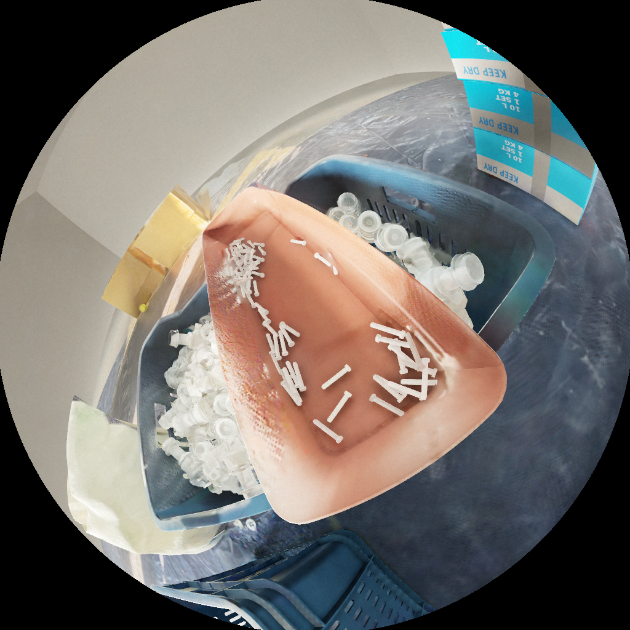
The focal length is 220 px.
Where along the depth axis is the stacked blue cartons at (477,125), counting from the camera?
The camera is 12.2 inches from the stacked blue cartons at (477,125).
checking depth order, the cardboard box at (188,216) or the spot at pixel (336,422) nearer the camera?
The nearer one is the spot at pixel (336,422).
If I'm looking through this camera, how far away is the spot at pixel (378,412)?
About 5.1 inches from the camera.
Measure the cardboard box at (188,216) to the stacked blue cartons at (477,125), straight line.
Close to 62.0 inches.
How far does the spot at pixel (378,412) sit from the spot at pixel (493,164)?
Straight line: 28.1 inches.
